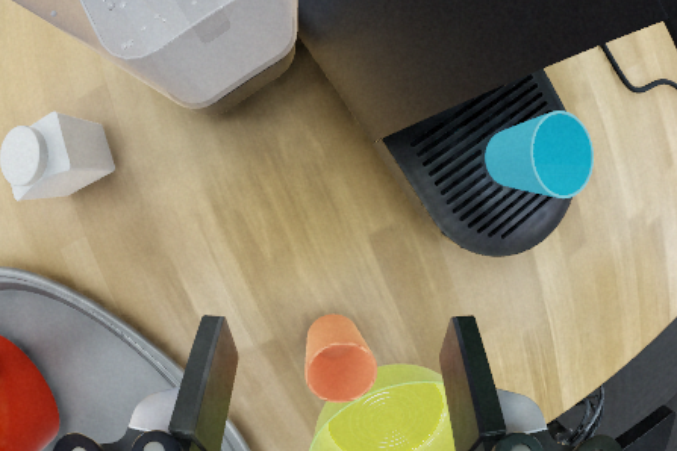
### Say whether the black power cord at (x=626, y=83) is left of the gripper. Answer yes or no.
no

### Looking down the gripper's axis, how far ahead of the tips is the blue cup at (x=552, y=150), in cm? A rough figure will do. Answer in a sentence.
In the gripper's forward direction, the gap from the tips to the blue cup at (x=552, y=150) measures 10 centimetres.

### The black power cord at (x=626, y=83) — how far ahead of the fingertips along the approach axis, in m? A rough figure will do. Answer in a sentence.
The black power cord at (x=626, y=83) lies ahead of the gripper tips, along the gripper axis, by 0.19 metres.

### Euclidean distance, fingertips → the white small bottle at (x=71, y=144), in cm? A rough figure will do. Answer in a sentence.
The Euclidean distance from the gripper fingertips to the white small bottle at (x=71, y=144) is 16 centimetres.

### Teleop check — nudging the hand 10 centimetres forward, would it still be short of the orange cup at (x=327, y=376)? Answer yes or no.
no

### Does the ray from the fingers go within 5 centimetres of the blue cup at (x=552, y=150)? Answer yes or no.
no

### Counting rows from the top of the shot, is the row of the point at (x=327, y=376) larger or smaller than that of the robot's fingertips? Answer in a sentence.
The row number is larger for the point at (x=327, y=376).

